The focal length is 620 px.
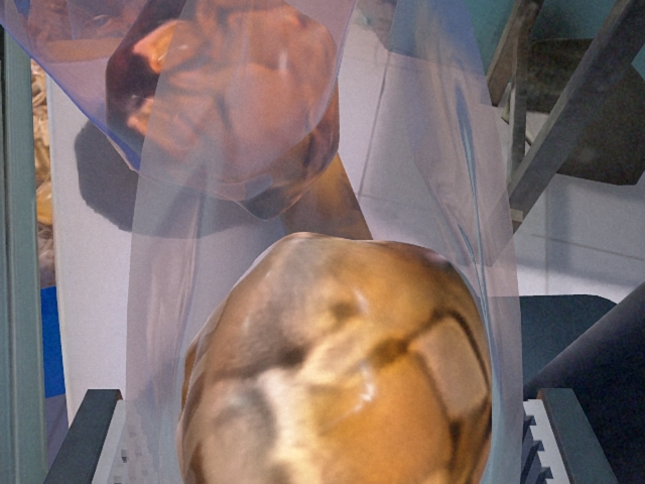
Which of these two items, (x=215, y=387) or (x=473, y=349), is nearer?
(x=215, y=387)

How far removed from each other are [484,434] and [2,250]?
0.690ft

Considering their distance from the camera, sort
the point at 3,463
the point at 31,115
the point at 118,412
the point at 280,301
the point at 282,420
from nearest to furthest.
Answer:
1. the point at 118,412
2. the point at 282,420
3. the point at 280,301
4. the point at 3,463
5. the point at 31,115

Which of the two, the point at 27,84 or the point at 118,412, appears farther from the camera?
the point at 27,84

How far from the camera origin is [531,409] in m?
0.091

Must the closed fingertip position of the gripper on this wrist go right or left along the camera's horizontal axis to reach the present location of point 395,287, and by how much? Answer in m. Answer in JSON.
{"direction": "right", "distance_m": 0.022}

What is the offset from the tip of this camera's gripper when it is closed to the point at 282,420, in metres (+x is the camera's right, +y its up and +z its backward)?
(-0.012, -0.020, -0.071)

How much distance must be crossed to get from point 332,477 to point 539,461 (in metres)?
0.101

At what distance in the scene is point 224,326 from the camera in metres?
0.196

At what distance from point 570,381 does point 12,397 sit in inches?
15.71

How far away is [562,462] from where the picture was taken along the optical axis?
84 millimetres

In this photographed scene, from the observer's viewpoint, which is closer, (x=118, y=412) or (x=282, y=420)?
(x=118, y=412)

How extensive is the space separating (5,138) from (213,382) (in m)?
0.217

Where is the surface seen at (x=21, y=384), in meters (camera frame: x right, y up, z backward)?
(-0.135, -0.064, -0.278)

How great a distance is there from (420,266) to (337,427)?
6.5cm

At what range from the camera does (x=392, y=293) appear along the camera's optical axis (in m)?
0.197

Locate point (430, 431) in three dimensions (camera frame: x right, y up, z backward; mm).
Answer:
(32, -56, -185)

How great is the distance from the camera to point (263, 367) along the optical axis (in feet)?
0.599

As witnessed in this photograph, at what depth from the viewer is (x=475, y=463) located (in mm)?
193

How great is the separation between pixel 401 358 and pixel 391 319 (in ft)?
0.041

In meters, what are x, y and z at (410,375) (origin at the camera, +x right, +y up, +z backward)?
(0.027, -0.040, -0.188)

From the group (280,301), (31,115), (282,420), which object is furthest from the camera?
(31,115)

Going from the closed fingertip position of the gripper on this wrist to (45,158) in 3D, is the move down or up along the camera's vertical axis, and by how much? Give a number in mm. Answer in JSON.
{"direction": "up", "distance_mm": 136}

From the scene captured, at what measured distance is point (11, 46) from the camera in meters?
0.379

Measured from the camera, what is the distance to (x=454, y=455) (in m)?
0.188

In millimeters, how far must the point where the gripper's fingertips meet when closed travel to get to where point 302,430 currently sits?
74

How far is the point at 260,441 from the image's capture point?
171mm
